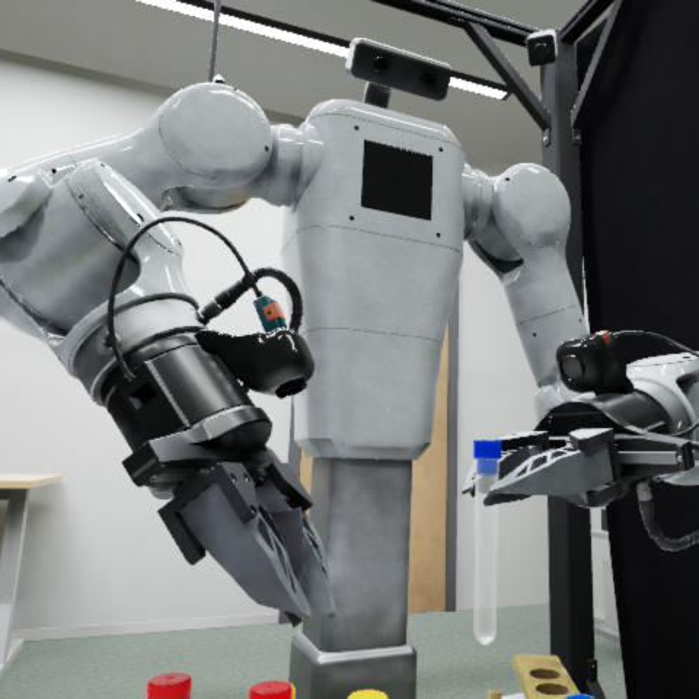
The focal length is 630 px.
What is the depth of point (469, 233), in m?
0.82
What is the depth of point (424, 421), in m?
0.73
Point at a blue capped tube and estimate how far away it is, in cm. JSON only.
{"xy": [487, 466], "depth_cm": 35.0}
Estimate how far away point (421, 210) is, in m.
0.74
